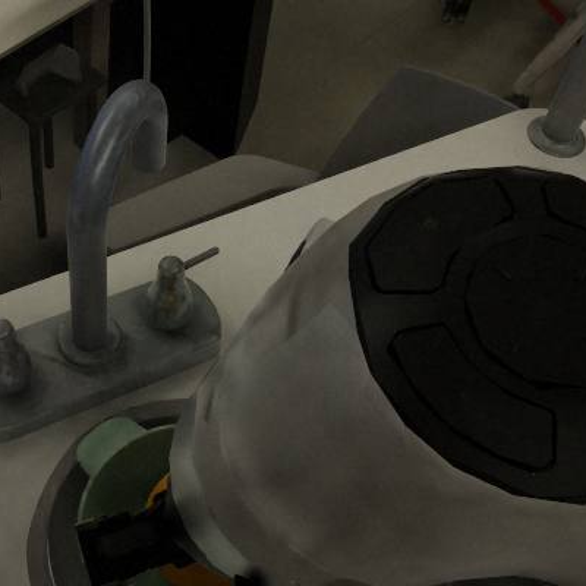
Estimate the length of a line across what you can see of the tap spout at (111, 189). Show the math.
True size ≈ 12.8 cm
Opposite edges: (71, 314), (147, 82)
Apparent size = √((147 − 71)² + (314 − 82)²) = 244 px
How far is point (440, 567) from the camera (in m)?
0.197
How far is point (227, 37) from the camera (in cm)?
170.1
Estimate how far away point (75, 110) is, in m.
1.834
